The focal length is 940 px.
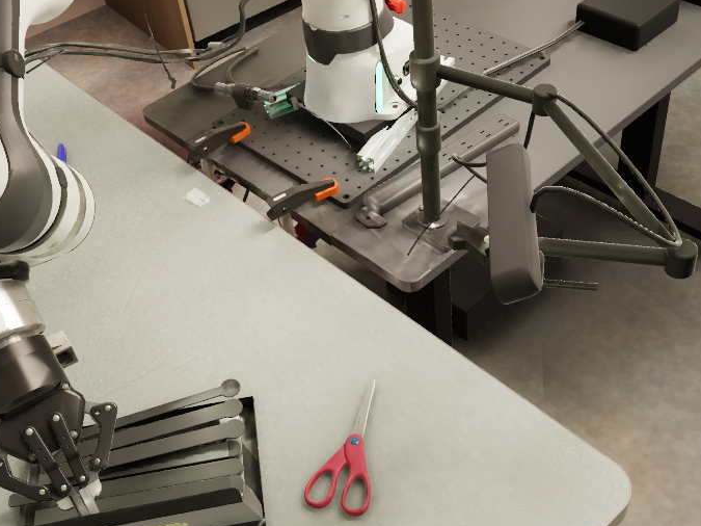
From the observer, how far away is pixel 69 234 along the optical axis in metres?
0.835

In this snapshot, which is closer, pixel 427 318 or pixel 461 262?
pixel 427 318

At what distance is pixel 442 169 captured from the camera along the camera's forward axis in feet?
4.289

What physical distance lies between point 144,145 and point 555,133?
624mm

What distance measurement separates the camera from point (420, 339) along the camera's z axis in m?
1.125

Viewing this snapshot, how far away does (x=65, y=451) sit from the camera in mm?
817

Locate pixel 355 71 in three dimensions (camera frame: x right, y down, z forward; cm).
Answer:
(0.7, -26.5, 130.7)

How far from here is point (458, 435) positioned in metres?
1.022

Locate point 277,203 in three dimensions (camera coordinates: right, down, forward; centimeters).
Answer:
(-9.7, -8.0, 126.0)

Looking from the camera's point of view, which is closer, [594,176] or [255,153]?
[255,153]

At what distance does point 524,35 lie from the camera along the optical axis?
156.5 centimetres

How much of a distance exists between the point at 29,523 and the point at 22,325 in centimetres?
28.5

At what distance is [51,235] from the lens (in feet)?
2.630

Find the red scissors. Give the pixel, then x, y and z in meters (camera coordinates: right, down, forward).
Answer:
(352, 448), at (0.002, 0.199, 1.011)

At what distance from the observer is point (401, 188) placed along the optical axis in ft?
4.205

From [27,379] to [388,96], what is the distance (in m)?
0.730

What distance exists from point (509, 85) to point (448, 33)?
0.568 metres

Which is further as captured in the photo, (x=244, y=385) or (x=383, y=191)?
(x=383, y=191)
